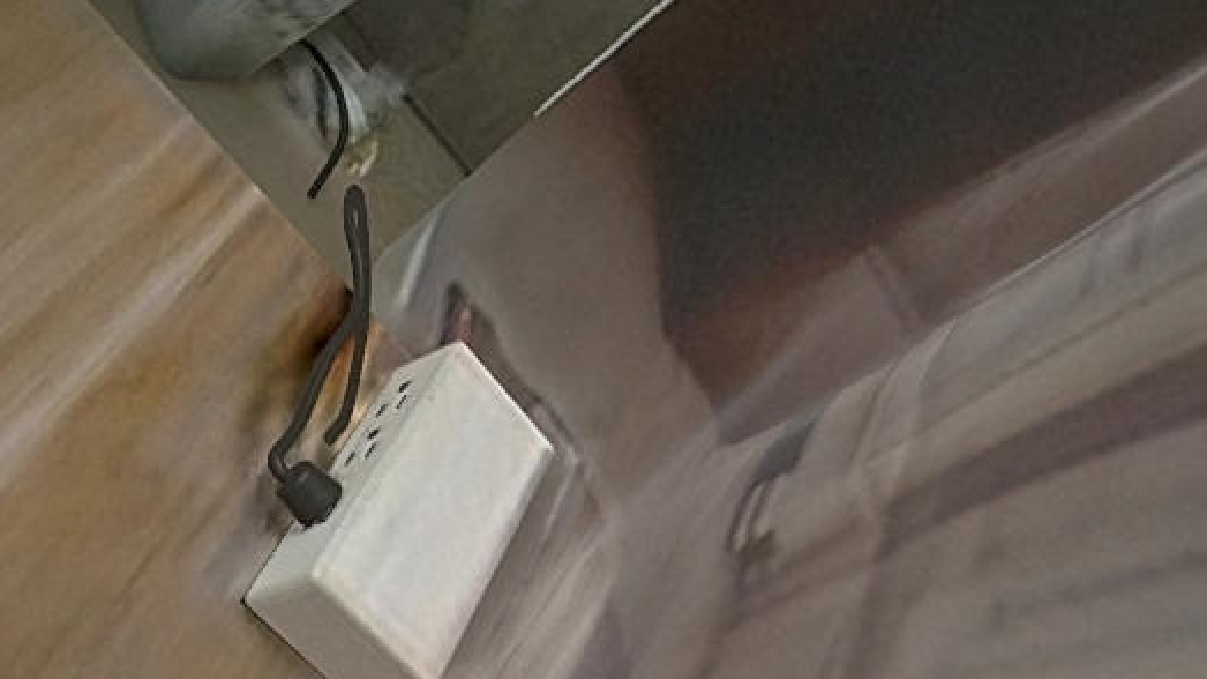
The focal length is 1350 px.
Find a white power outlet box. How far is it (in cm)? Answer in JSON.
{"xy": [384, 543], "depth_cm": 50.7}
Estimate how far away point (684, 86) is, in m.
0.678
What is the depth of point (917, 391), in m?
0.400
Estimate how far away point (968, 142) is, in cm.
56.5
